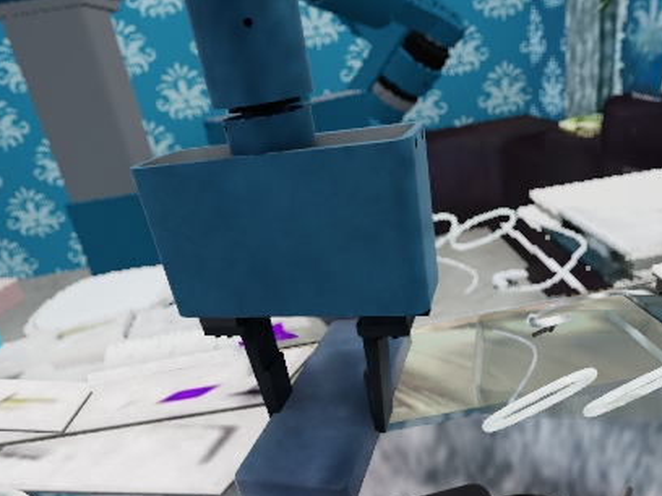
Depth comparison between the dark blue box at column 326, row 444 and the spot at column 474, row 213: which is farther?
The spot at column 474, row 213.
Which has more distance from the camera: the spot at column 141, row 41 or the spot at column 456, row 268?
The spot at column 456, row 268.
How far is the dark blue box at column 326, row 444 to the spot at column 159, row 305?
About 19.5 centimeters.
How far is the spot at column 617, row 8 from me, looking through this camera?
About 35.8 centimeters.
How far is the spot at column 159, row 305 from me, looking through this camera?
About 41.3 centimeters.
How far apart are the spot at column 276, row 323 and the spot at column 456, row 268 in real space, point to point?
About 15.0 centimeters.
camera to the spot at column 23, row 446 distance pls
About 36.0 centimeters.
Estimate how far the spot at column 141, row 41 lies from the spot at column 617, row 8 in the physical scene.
About 31.1 centimeters.
